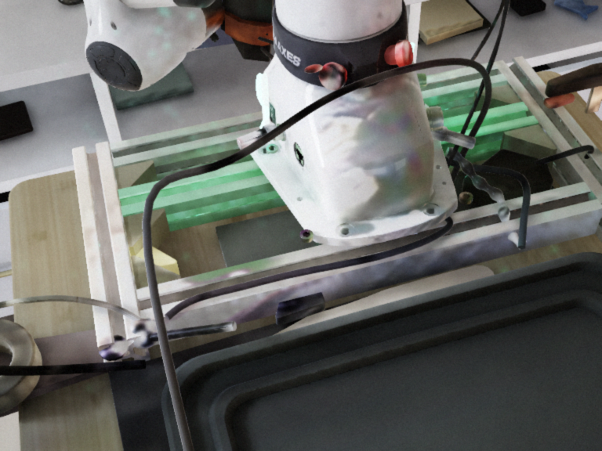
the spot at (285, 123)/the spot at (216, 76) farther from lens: The spot at (216, 76).
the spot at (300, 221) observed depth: 27.4 inches.
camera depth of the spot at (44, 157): 52.3 inches.
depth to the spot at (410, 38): 53.0 inches.
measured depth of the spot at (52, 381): 25.8 inches.
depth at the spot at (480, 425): 24.1 inches.
